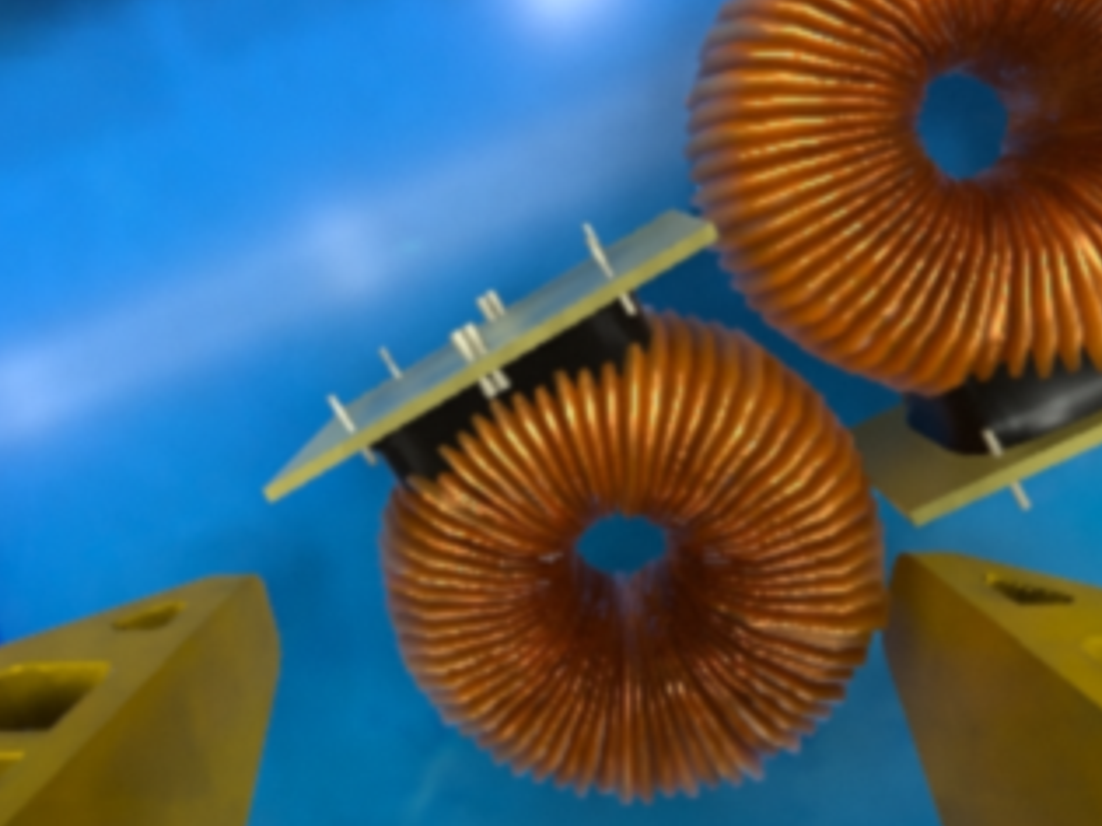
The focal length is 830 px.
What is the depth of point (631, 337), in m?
0.08
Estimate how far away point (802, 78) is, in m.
0.07
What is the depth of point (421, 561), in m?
0.09
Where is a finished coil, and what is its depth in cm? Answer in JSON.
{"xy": [488, 474], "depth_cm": 8.2}
